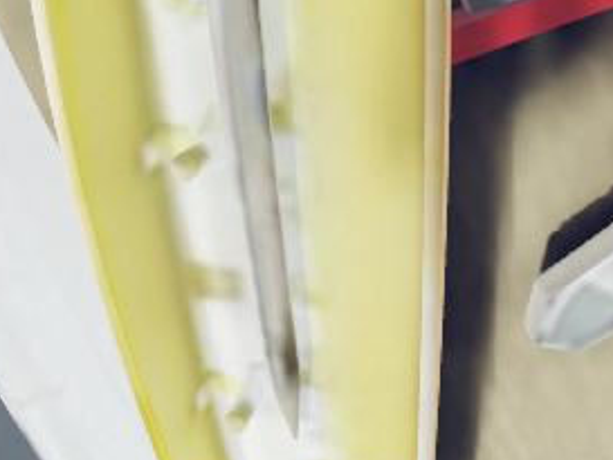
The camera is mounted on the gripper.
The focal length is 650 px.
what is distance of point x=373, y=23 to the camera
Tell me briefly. The photo places point x=373, y=23 at a depth of 103 millimeters.
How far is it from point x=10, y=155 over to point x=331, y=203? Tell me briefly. The straight-line distance between point x=10, y=155 and point x=331, y=203 is 101 millimeters.
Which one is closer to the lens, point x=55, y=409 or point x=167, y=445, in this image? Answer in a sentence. In this photo, of point x=55, y=409 and point x=167, y=445, the one closer to the camera is point x=167, y=445.
